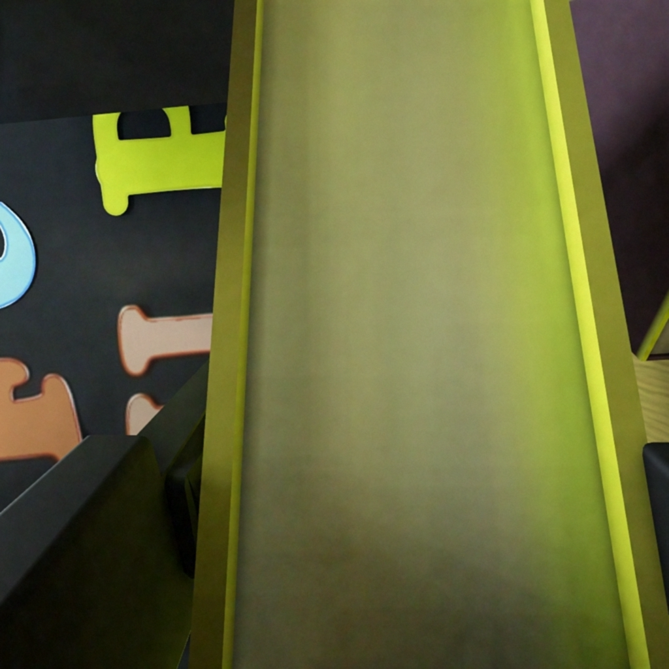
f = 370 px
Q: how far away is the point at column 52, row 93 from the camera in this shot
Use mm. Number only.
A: 427
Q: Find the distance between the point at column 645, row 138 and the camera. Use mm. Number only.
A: 186
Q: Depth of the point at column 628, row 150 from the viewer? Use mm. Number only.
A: 197
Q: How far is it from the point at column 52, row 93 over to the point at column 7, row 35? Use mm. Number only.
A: 83
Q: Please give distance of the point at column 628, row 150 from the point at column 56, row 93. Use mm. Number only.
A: 560
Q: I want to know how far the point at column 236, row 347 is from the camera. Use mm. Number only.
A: 33
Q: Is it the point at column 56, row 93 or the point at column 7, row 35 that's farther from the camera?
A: point at column 56, row 93
